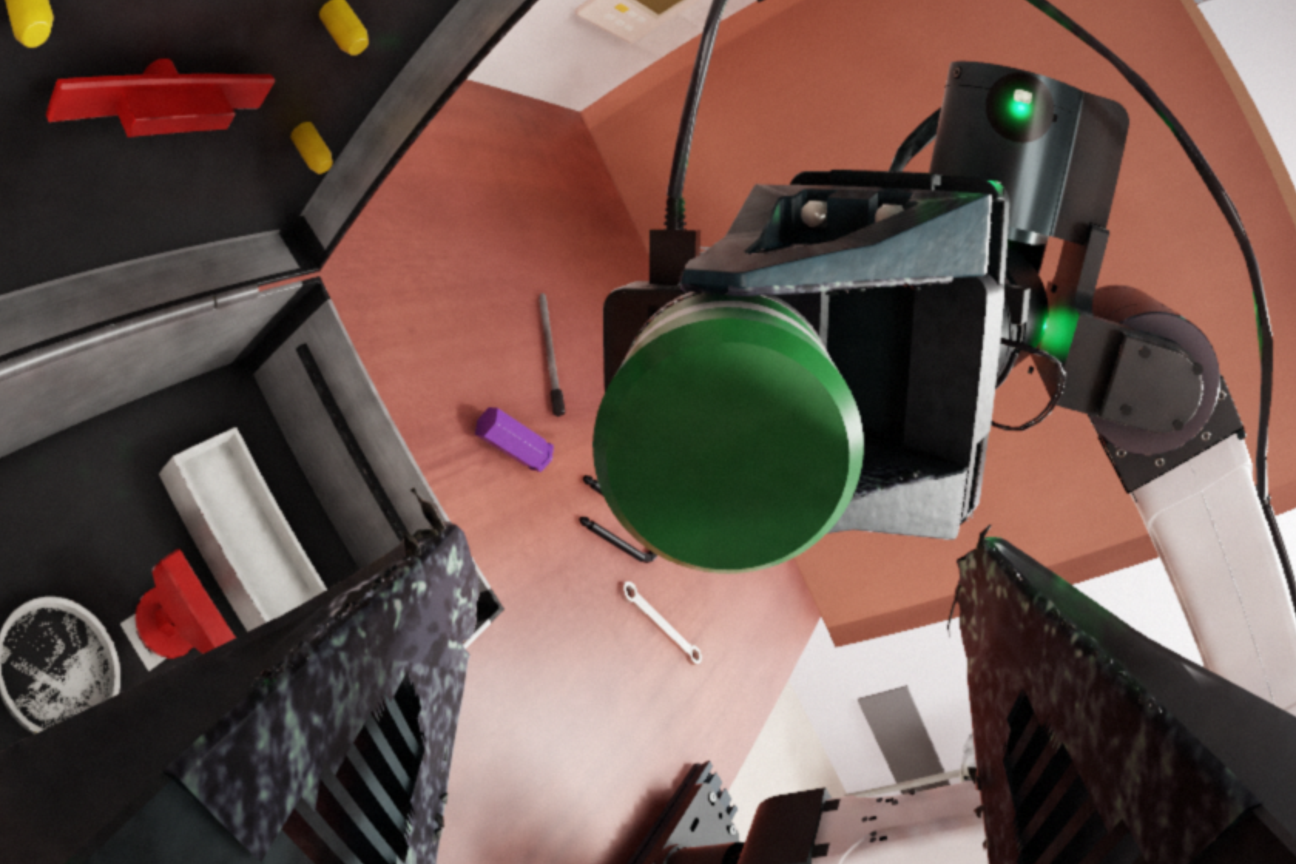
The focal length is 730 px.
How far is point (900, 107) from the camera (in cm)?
80.3
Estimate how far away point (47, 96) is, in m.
0.107
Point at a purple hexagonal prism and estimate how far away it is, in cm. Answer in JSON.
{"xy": [537, 459], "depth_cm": 57.1}
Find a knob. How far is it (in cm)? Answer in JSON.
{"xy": [170, 619], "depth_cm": 21.2}
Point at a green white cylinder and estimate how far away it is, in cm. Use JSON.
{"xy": [766, 468], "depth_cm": 11.6}
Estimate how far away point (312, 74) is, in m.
0.191
